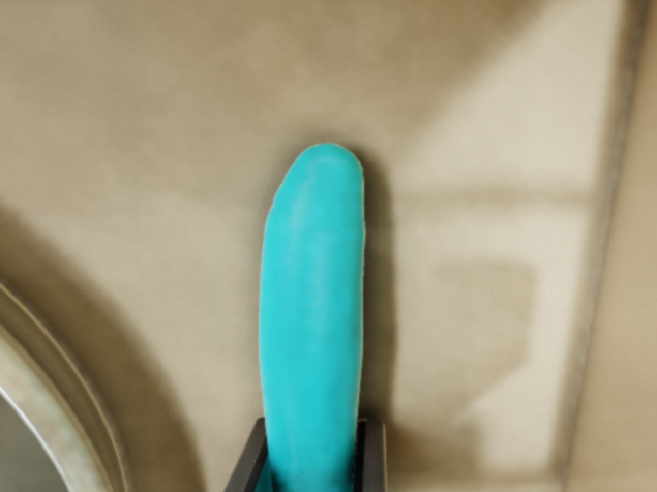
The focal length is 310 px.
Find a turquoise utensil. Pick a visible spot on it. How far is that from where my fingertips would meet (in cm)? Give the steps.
Where the fingertips would meet: at (320, 459), depth ≈ 7.5 cm
Turquoise utensil: at (302, 231), depth ≈ 5.2 cm
Ahead = object depth − fingertip depth = 5.2 − 7.5 = -2.3 cm
Right of the fingertips ≈ 0.1 cm
Down from the fingertips ≈ -5.8 cm
Total distance = √(ahead² + right² + down²) = √((-2.3)² + 0.1² + (-5.8)²) = 6.2 cm
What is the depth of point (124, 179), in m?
0.061
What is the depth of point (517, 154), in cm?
6.6
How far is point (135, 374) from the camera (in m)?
0.070
